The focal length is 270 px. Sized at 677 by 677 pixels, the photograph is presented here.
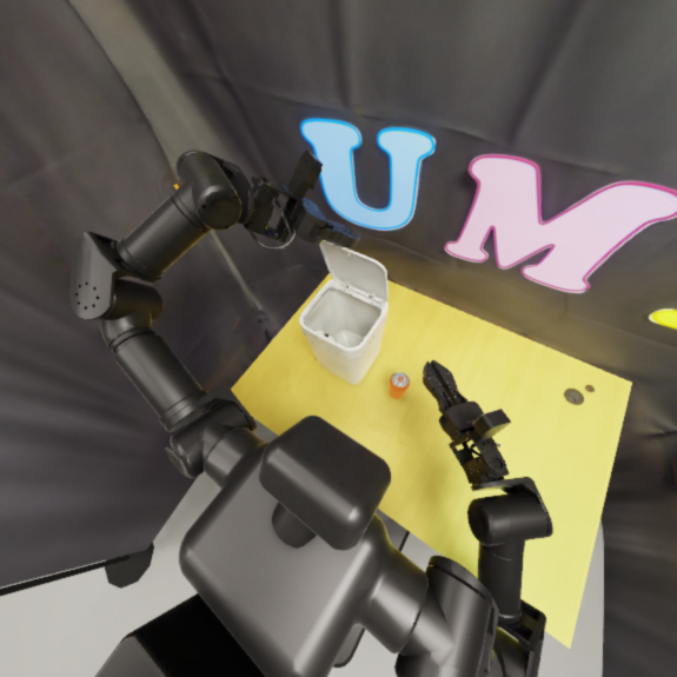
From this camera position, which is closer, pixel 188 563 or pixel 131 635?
pixel 131 635

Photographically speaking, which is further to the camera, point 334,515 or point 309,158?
point 309,158

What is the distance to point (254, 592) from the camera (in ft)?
1.036

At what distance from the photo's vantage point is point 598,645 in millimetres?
1059

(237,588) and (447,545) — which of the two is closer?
(237,588)

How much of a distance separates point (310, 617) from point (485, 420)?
1.292ft

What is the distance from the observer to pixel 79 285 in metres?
0.452

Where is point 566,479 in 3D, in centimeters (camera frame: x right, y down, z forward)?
(68.3, 43.0, 77.6)

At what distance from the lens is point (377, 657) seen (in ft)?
3.616

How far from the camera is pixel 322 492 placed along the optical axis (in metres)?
0.280

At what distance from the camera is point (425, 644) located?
0.972ft

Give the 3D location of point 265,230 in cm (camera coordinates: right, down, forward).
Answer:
(-15.2, -21.9, 58.1)

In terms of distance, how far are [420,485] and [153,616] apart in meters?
1.550

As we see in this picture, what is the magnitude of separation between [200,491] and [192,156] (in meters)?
1.688

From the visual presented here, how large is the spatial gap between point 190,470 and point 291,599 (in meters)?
0.250

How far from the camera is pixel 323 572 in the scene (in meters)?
0.322

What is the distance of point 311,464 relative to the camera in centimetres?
30.0
